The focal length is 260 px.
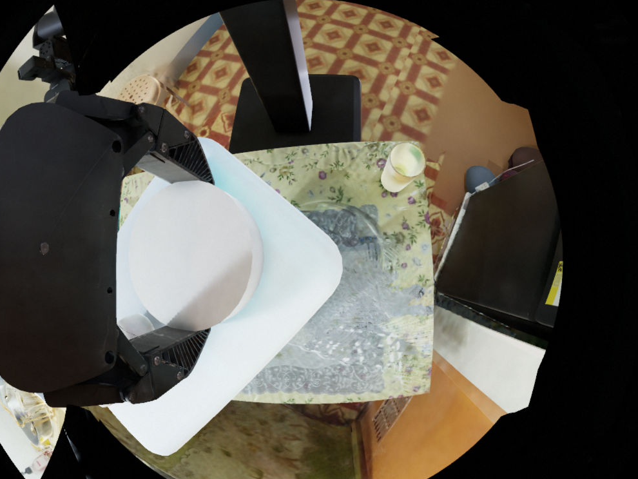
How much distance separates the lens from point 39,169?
36mm

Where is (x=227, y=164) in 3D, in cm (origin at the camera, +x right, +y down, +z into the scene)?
(-6.6, -5.4, 17.8)

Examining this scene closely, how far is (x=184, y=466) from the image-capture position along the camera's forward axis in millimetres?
507

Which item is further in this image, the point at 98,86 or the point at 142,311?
the point at 142,311

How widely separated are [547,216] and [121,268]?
0.888m

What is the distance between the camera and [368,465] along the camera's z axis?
2.601 feet

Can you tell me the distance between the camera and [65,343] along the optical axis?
4.2 cm

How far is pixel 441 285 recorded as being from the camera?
1.105 m

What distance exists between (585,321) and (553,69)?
1.6cm

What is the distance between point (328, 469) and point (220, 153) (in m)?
1.147

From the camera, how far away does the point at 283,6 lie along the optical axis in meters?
0.403

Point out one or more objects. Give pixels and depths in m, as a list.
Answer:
- pale yellow cup (406, 162): 0.497 m
- beige stool (135, 91): 0.945 m

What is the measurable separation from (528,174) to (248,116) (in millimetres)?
1147

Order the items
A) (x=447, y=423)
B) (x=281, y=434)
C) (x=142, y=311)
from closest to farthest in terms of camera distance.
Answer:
1. (x=142, y=311)
2. (x=447, y=423)
3. (x=281, y=434)

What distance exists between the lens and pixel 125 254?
177mm

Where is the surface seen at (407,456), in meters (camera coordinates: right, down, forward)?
(0.296, 0.714, 0.626)

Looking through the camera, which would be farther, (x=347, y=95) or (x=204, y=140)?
(x=347, y=95)

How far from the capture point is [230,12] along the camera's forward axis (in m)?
0.400
